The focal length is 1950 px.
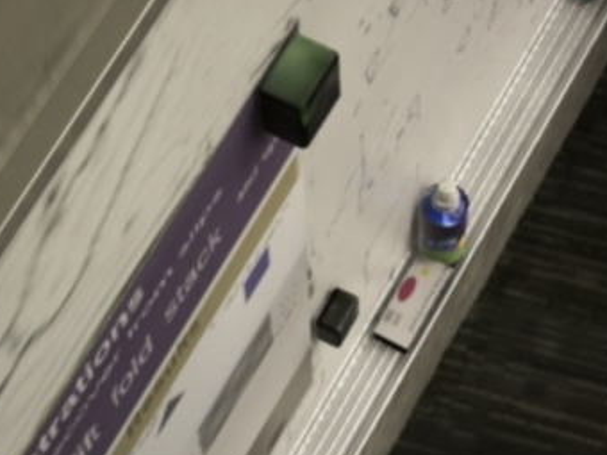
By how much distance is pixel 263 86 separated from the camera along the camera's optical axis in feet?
4.93

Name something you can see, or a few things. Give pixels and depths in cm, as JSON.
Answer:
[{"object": "board eraser", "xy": [290, 95], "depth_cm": 149.9}]

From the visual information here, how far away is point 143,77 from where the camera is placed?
4.172 feet

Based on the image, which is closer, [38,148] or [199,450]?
[38,148]

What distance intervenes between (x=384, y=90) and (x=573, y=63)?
709mm

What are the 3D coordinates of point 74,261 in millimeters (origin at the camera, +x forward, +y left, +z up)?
(1309, 154, -23)

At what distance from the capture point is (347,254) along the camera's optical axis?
2.11 m

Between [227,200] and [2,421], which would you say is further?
[227,200]

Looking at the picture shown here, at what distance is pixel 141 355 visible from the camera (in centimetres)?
155.1

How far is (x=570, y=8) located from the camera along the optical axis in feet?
8.55

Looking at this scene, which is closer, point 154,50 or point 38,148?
point 38,148

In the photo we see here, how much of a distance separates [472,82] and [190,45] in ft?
3.36

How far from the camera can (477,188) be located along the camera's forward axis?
2500 millimetres

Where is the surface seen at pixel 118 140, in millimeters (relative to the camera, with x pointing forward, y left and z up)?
(1282, 122, 58)

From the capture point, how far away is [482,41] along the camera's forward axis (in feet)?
7.41

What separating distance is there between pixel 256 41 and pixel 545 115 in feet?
3.70

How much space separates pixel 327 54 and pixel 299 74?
0.091 feet

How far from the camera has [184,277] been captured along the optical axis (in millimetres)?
1562
